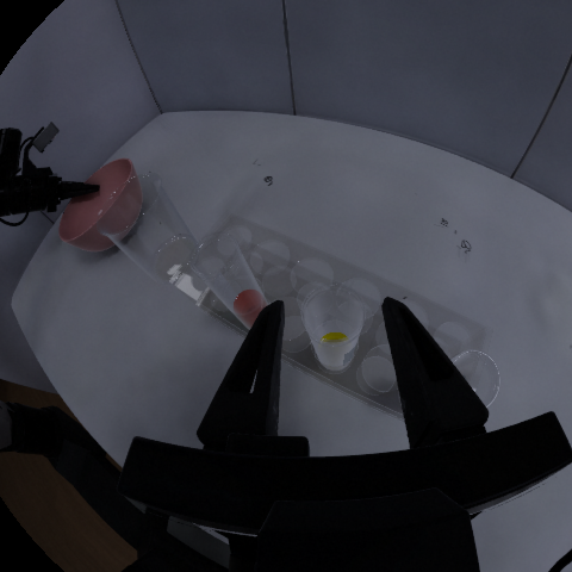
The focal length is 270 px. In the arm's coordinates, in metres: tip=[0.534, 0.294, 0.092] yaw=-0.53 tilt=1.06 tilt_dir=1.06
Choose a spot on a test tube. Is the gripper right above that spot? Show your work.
Test tube: pixel (346, 308)
Spot straight below the gripper: (333, 348)
Error right in the image ≈ 0.007 m
Error up in the image ≈ 0.011 m
Image right, in the arm's axes = (cos(yaw), sin(yaw)) = (cos(-0.53), sin(-0.53)) = (0.863, -0.506)
Image up, in the arm's axes = (-sin(yaw), cos(yaw)) = (0.506, 0.863)
Move = error right × image right + error up × image up = 0.007 × (0.863, -0.506) + 0.011 × (0.506, 0.863) = (0.012, 0.006) m
New position = tip + move = (0.534, 0.294) + (0.012, 0.006) = (0.546, 0.300) m
Length of the move = √(0.012² + 0.006²) = 0.013 m
Lined up (within 0.02 m)? 0.013 < 0.02, so yes
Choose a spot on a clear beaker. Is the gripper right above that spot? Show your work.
Clear beaker: pixel (135, 223)
Spot straight below the gripper: (333, 348)
Error right in the image ≈ -0.159 m
Error up in the image ≈ 0.086 m
Image right, in the arm's axes = (cos(yaw), sin(yaw)) = (cos(-0.53), sin(-0.53)) = (0.863, -0.506)
Image up, in the arm's axes = (-sin(yaw), cos(yaw)) = (0.506, 0.863)
Move = error right × image right + error up × image up = -0.159 × (0.863, -0.506) + 0.086 × (0.506, 0.863) = (-0.094, 0.155) m
New position = tip + move = (0.534, 0.294) + (-0.094, 0.155) = (0.440, 0.449) m
Length of the move = √((-0.094)² + 0.155²) = 0.181 m
Lined up (within 0.02 m)? 0.181 ≥ 0.02, so no
